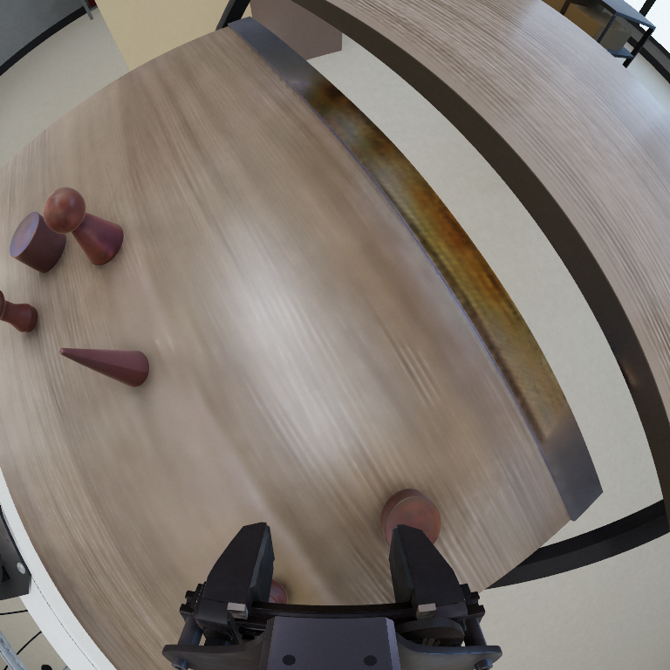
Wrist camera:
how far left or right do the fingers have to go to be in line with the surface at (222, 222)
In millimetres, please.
left 80 millimetres
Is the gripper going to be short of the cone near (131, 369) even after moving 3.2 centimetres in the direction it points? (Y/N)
Y
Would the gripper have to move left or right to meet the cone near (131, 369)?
left
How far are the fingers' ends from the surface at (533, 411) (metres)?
approximately 0.157 metres
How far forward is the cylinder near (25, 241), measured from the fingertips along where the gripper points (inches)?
approximately 3.4 inches
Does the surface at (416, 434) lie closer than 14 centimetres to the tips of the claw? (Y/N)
Y
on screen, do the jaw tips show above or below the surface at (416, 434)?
below
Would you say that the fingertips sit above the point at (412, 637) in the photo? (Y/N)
Y
